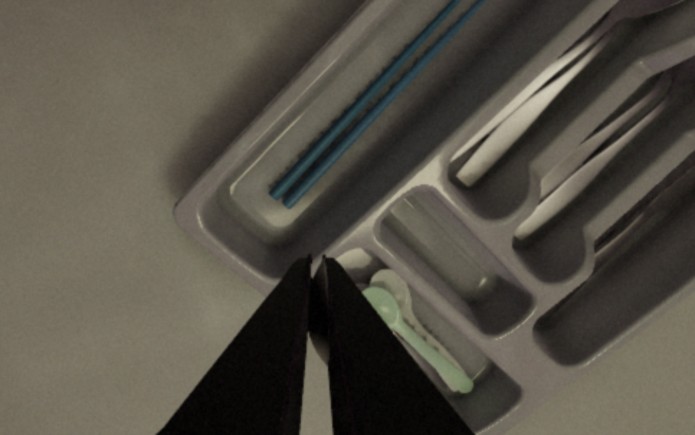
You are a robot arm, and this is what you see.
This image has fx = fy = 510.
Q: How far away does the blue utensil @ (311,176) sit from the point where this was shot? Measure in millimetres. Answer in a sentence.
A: Along the camera's viewing axis, the blue utensil @ (311,176) is 318 mm out.
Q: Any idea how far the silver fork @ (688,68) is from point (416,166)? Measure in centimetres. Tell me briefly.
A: Straight-line distance, the silver fork @ (688,68) to point (416,166): 20.4 cm.
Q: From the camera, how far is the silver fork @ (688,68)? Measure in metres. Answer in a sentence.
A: The z-distance from the camera to the silver fork @ (688,68) is 0.348 m.
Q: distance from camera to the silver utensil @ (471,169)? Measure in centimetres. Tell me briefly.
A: The depth of the silver utensil @ (471,169) is 34.4 cm.
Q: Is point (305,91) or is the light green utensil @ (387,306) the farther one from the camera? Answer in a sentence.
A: Depth comparison of point (305,91) and the light green utensil @ (387,306): the farther is the light green utensil @ (387,306).
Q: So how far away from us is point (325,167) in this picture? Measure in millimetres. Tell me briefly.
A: Point (325,167) sits 318 mm from the camera.
